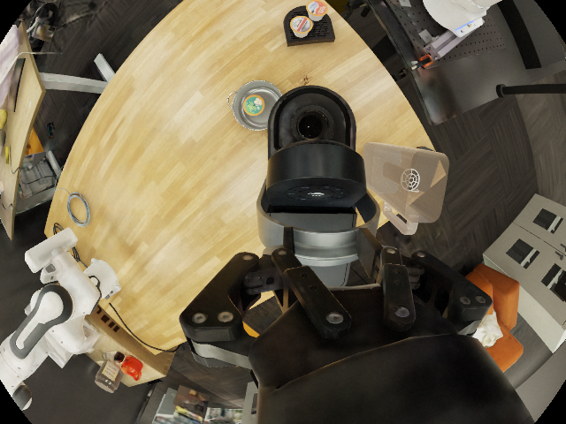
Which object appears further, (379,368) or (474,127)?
(474,127)

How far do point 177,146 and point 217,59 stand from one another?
0.859 feet

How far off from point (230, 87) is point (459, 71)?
26.35 inches

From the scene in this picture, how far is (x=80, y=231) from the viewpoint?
0.689m

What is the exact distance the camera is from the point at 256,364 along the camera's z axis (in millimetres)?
61

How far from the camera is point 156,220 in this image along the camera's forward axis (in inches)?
25.46

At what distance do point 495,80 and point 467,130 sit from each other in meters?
0.931

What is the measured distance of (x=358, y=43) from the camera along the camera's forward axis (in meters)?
0.453

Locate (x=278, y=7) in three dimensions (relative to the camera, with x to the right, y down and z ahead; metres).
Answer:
(-0.013, -0.541, 0.427)

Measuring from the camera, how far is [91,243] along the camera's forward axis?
0.703 meters

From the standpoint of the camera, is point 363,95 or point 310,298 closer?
point 310,298

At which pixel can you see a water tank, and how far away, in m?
(404, 179), 0.329 m

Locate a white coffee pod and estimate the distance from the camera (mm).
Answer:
[316, 12], 374 mm

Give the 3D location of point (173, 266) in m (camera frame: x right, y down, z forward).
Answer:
(-0.375, 0.187, 0.702)

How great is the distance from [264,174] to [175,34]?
0.502 m

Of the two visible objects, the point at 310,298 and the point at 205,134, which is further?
the point at 205,134

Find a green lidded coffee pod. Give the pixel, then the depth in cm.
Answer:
[251,106], 48.6 cm

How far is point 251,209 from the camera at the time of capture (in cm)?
62.0

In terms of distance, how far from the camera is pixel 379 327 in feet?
0.233

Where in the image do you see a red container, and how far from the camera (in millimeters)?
[133, 365], 803 millimeters

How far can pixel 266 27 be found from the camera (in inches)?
17.74
